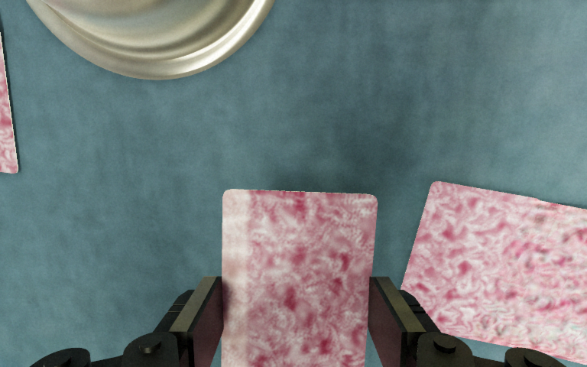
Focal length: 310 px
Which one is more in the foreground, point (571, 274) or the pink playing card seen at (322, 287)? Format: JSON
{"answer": "pink playing card seen at (322, 287)"}
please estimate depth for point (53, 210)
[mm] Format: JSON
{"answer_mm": 182}
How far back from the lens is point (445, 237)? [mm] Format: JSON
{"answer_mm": 171}
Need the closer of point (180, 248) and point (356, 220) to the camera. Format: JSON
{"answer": "point (356, 220)"}
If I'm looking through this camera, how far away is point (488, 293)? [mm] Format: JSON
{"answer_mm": 178}
